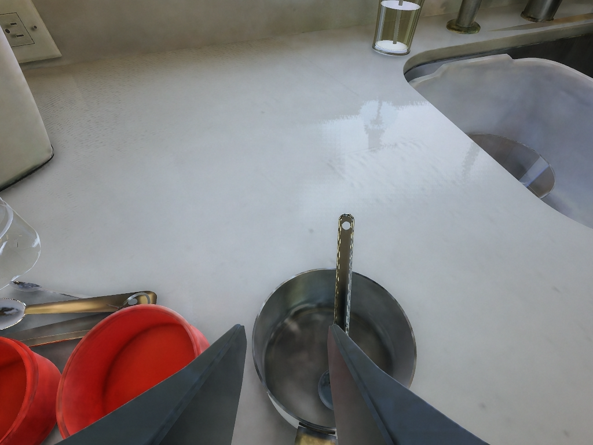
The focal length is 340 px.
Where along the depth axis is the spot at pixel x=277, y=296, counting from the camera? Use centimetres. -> 20.3 cm
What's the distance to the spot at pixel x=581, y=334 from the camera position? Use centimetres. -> 22.5 cm
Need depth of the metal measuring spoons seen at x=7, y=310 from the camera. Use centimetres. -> 23.4 cm
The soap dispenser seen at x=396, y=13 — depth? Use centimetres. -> 45.8 cm
